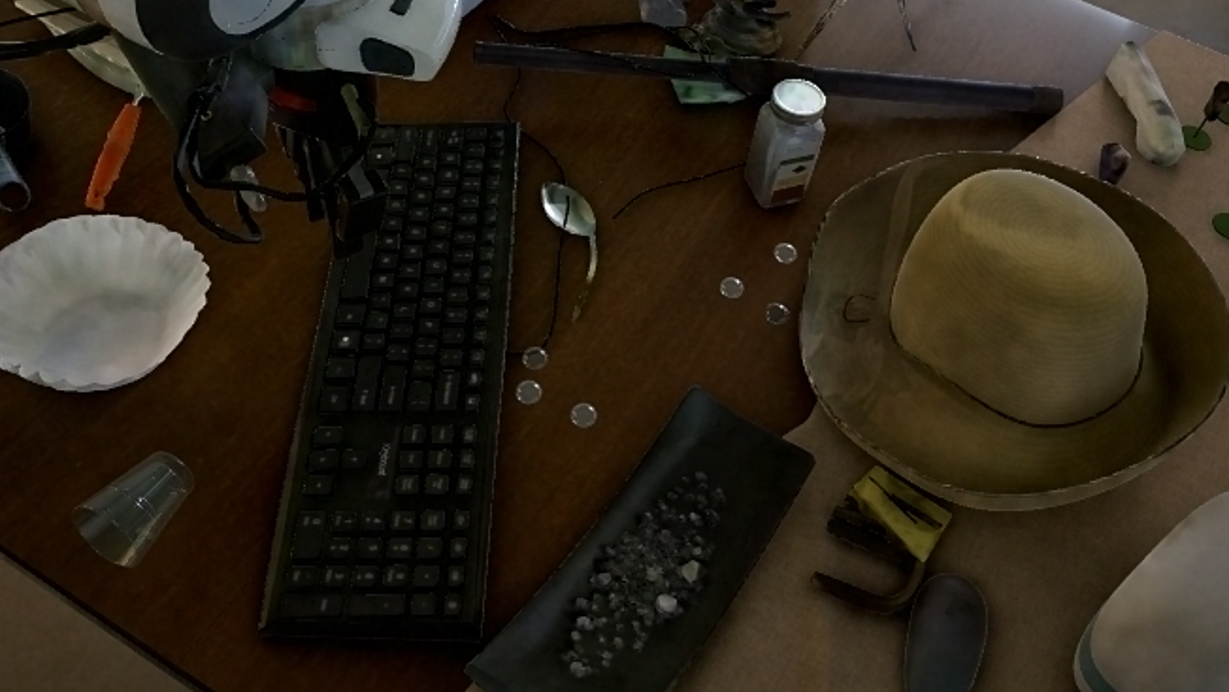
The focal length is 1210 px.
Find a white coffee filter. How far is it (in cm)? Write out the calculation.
Position in the image: (85, 304)
Edges: (7, 247), (168, 354)
Apparent size = √((168 - 7)² + (354 - 247)²) = 193 px
Real size ≈ 13.8 cm
Distance from the camera = focal length × real size / apparent size = 1210 × 13.8 / 193 = 86.5 cm
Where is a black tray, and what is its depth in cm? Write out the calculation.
Position in the image: (624, 636)
Edges: (590, 528), (716, 626)
Apparent size = √((716 - 590)² + (626 - 528)²) = 160 px
Real size ≈ 10.3 cm
Distance from the camera = focal length × real size / apparent size = 1210 × 10.3 / 160 = 77.9 cm
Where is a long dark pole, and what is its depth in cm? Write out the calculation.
Position in the image: (837, 83)
Edges: (726, 78), (1061, 108)
Apparent size = √((1061 - 726)² + (108 - 78)²) = 336 px
Real size ≈ 32.2 cm
Distance from the camera = focal length × real size / apparent size = 1210 × 32.2 / 336 = 116.0 cm
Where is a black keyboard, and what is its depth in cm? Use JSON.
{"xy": [340, 564], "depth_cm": 76.6}
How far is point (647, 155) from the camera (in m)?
1.05
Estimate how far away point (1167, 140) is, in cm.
109.2
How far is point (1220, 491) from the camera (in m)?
0.89
